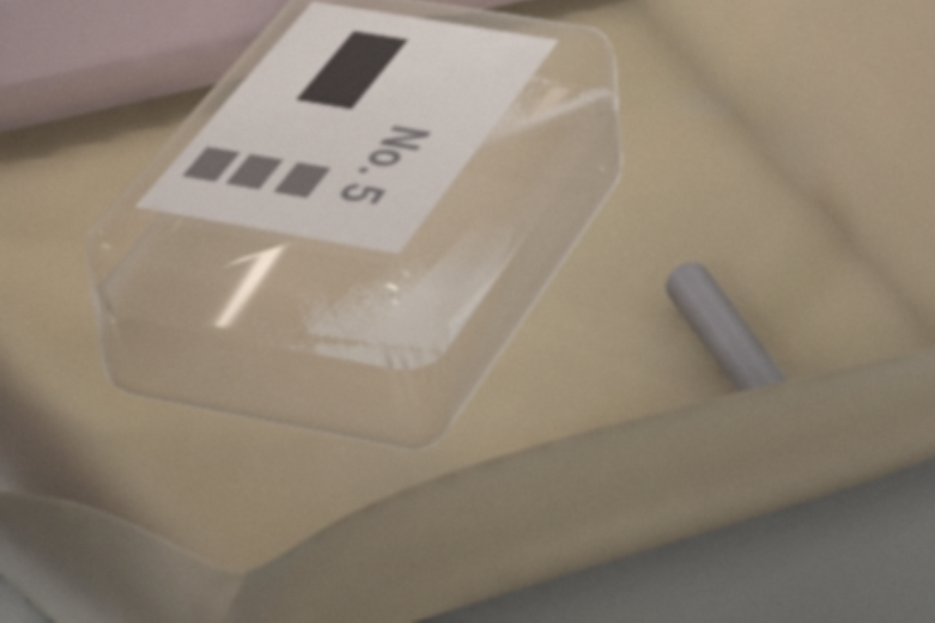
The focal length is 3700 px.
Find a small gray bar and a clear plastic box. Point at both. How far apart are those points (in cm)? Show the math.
Small gray bar: at (734, 337), depth ≈ 39.5 cm
Clear plastic box: at (355, 318), depth ≈ 37.3 cm
Offset across the image ≈ 3.8 cm
Depth offset = 39.5 - 37.3 = 2.2 cm
Total distance = √(offset across the image² + depth offset²) = √(3.8² + 2.2²) = 4.4 cm
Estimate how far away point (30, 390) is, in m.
0.394
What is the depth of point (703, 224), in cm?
42.2
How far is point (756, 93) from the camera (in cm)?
43.9
